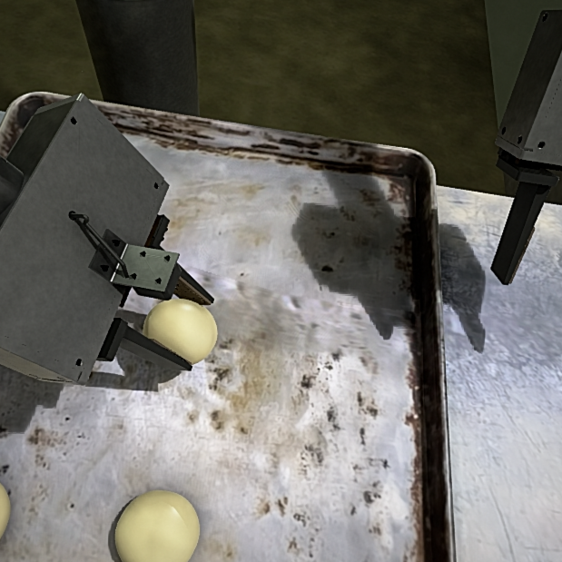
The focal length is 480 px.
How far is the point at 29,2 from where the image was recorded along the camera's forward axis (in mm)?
1766

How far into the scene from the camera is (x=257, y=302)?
46.7 centimetres

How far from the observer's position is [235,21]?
6.082ft

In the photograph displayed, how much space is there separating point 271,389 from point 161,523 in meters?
0.141

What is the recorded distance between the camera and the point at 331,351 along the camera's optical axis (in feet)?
1.487

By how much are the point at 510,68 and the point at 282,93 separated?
0.834m

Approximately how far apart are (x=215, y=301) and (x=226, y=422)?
0.375 feet

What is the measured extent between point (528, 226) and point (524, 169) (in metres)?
0.040

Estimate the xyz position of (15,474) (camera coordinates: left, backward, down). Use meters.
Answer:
(0.207, -0.372, 0.151)

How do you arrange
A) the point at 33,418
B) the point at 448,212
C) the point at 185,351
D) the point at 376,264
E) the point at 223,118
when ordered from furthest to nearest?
the point at 223,118
the point at 448,212
the point at 376,264
the point at 33,418
the point at 185,351

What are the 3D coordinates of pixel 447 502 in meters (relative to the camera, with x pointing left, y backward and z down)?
(-0.133, -0.386, 0.178)

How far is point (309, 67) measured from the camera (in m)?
1.791

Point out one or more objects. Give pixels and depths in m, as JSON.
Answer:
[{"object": "dough ball", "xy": [144, 527], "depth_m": 0.340}]

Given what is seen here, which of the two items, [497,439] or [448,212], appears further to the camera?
[448,212]

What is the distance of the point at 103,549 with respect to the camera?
35.9 centimetres

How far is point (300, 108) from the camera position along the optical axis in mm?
1697

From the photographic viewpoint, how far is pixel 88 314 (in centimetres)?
27.6

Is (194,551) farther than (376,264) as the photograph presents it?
No
